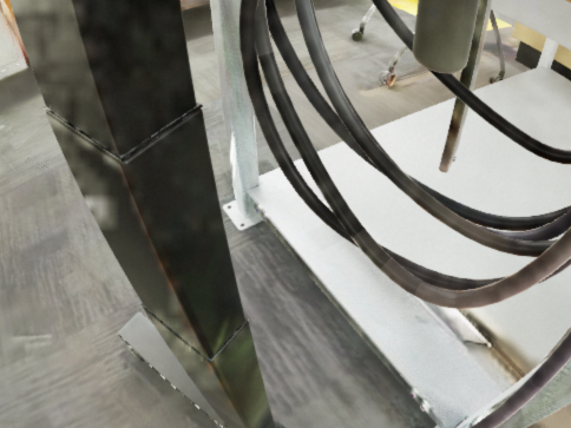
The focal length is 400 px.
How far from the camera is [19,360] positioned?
28.58 inches

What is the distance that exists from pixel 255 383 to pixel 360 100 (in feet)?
3.83

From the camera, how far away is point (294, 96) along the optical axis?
1.39m

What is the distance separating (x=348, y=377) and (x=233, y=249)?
398mm

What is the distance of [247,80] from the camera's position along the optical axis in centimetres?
14.6

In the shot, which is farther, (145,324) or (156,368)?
(145,324)

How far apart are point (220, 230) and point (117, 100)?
10.5cm

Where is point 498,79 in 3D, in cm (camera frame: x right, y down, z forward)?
(86.9, -55.4, 142.8)

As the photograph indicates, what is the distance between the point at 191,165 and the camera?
0.17m

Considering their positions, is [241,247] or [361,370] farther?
[241,247]

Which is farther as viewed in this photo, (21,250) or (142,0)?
(21,250)

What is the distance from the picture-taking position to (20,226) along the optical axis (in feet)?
3.26

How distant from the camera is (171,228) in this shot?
0.18 m

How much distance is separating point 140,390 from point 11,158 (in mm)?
1027

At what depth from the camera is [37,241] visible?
957 millimetres

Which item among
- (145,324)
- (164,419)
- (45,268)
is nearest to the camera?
(164,419)

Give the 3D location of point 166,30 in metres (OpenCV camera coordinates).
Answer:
(-0.043, -0.066, 0.130)

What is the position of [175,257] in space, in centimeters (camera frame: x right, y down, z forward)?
(-5.5, 2.2, 19.5)

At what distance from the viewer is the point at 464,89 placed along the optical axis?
0.505 ft

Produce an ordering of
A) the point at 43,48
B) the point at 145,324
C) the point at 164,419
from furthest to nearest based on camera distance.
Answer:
1. the point at 145,324
2. the point at 164,419
3. the point at 43,48

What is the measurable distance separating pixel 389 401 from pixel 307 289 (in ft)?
0.97

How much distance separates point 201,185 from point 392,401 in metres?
0.66

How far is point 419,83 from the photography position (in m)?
1.46
